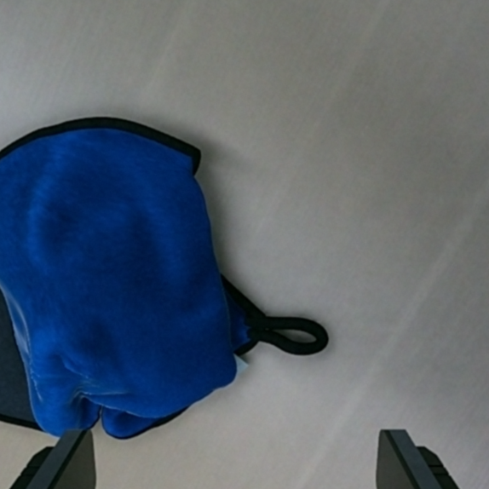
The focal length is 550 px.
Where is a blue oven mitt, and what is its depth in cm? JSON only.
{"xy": [80, 333], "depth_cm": 24.5}
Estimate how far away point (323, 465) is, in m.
0.34
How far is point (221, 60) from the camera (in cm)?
28.0
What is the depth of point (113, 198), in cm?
26.5
